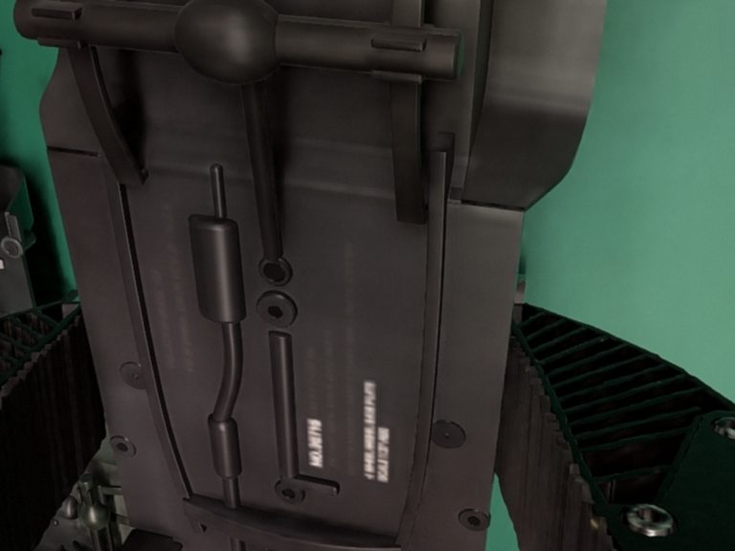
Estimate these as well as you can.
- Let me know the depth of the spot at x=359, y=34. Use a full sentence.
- The z-distance from the camera to the spot at x=359, y=34 is 9.1 centimeters.
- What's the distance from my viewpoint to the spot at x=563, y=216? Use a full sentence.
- From the lens, the spot at x=563, y=216 is about 22.0 centimeters away.
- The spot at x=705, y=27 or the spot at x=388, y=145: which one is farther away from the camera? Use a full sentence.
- Between the spot at x=705, y=27 and the spot at x=388, y=145, the object deeper in the scene is the spot at x=705, y=27.
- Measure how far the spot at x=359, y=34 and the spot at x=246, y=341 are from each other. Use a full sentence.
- A string stretched from the spot at x=359, y=34 to the spot at x=246, y=341 would measure 5.8 centimeters.
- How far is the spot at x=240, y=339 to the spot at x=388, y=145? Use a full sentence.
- Measured in 3D, the distance from the spot at x=240, y=339 to the spot at x=388, y=145 is 4.0 centimeters.
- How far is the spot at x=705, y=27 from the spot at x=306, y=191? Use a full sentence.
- The actual distance between the spot at x=705, y=27 and the spot at x=306, y=191 is close to 11.7 centimeters.
